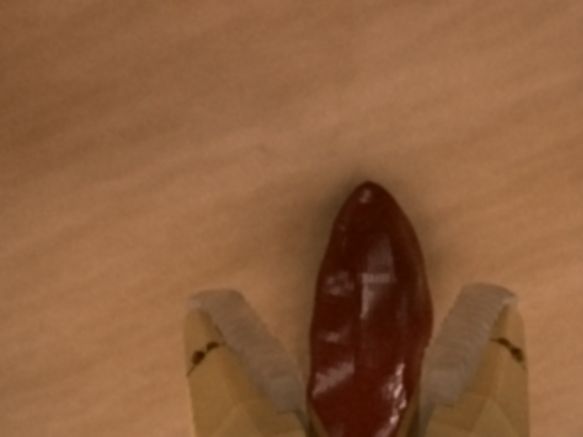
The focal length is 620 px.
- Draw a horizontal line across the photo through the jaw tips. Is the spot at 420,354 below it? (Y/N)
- Y
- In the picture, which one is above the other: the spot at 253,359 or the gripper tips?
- the gripper tips
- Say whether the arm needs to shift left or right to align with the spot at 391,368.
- right
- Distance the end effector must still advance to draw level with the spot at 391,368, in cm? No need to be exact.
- about 2 cm
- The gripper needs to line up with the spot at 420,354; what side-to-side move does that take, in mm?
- right 29 mm
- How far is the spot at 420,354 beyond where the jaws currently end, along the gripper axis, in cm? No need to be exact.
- about 3 cm
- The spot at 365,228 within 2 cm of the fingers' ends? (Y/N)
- N
